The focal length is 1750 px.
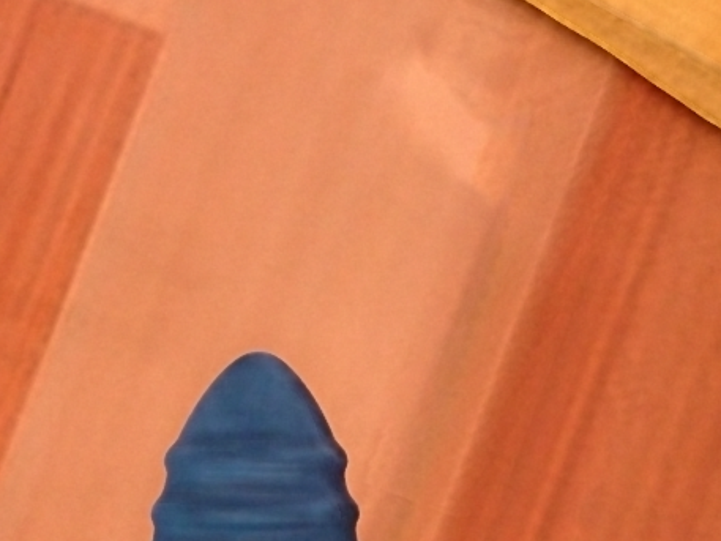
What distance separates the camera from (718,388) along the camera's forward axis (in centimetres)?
23.9

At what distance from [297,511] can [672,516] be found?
0.287ft

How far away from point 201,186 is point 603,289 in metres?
0.06

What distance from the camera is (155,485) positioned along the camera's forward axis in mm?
236

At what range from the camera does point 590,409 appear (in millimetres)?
238

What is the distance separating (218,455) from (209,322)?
7.2 centimetres

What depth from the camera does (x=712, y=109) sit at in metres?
0.24

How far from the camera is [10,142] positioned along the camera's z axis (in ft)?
0.78

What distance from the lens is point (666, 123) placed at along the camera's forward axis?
9.48 inches

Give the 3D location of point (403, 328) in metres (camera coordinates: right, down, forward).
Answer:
(0.006, 0.008, 0.238)

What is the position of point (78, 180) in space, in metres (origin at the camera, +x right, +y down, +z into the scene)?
(-0.038, -0.012, 0.239)

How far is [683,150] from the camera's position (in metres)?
0.24

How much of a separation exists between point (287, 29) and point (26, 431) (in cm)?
6.5

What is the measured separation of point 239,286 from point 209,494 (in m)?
0.07

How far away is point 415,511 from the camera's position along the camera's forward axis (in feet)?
0.78

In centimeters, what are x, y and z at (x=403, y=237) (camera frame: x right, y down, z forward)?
(0.6, -0.4, 23.9)

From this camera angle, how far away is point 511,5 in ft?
0.79
